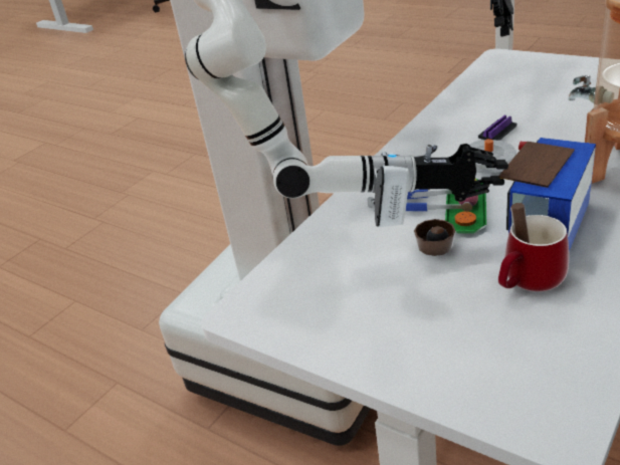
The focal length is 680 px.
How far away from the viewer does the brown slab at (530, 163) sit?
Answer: Around 1095 mm.
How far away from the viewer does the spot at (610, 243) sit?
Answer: Around 1092 mm.
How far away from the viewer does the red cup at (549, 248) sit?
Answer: Around 971 mm.
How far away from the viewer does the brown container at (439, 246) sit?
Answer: Around 1110 mm.
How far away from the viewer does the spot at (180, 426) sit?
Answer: Around 1862 mm.
